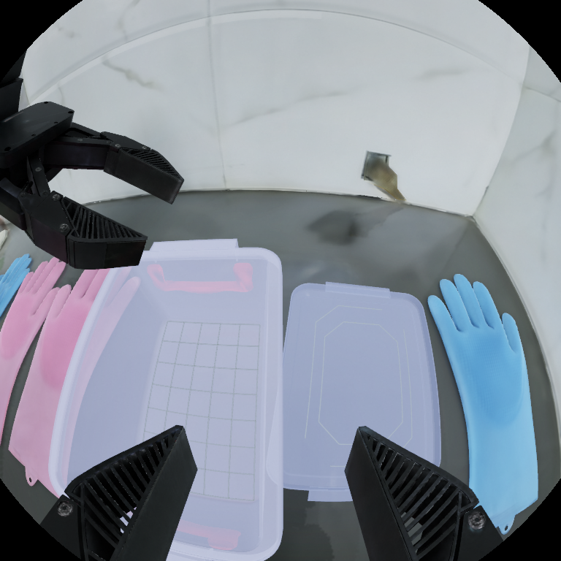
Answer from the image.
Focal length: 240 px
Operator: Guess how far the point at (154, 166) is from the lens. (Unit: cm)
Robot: Approx. 15.2 cm.
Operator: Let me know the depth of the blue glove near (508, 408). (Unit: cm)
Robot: Approx. 13.9 cm.
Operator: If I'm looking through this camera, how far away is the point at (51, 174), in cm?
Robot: Approx. 11.4 cm.
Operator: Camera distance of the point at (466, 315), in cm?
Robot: Approx. 21.5 cm.
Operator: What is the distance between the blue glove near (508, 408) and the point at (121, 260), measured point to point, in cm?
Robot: Approx. 36.8 cm.
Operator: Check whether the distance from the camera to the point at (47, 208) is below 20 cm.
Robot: Yep.
